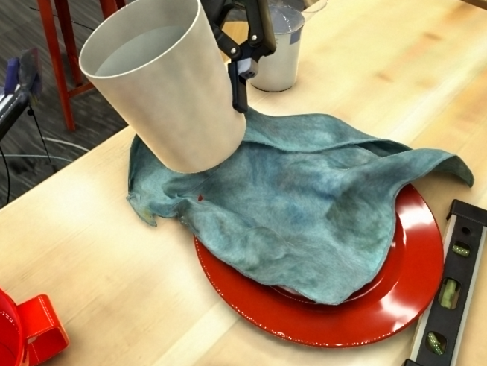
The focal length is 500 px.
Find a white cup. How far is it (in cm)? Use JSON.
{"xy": [184, 106], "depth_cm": 35.1}
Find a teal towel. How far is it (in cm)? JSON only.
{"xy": [328, 219], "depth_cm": 54.9}
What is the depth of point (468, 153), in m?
0.62
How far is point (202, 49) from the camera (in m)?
0.34
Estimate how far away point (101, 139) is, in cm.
199.2
